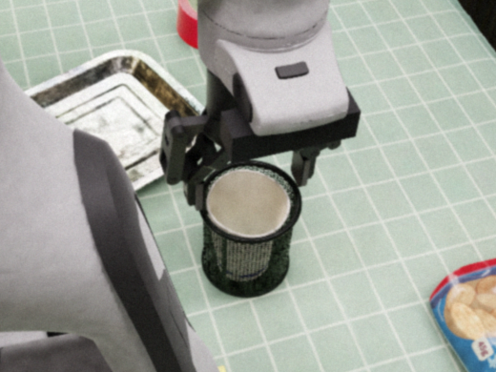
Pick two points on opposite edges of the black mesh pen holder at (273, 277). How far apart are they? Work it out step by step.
True span ≈ 12.8 cm
Opposite edges: (236, 297), (258, 161)
Apparent span = √((258 - 236)² + (297 - 161)²) = 138 px
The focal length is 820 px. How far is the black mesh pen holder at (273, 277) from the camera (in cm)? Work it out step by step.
Distance from the camera = focal length · true span / apparent span = 820 · 12.8 / 138 = 76.1 cm
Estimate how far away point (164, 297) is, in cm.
33.5
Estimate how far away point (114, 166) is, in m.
0.302
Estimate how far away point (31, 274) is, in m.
0.266
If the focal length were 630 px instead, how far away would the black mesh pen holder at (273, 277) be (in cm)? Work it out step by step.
Distance from the camera = focal length · true span / apparent span = 630 · 12.8 / 138 = 58.4 cm
